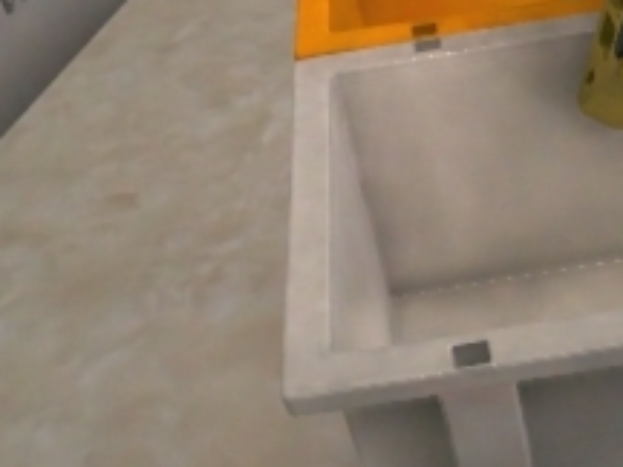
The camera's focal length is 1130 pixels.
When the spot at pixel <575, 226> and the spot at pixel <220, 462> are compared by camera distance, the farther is the spot at pixel <220, 462>.
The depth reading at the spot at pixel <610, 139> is 0.297m.
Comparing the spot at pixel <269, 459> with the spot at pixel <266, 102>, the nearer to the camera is the spot at pixel <269, 459>.
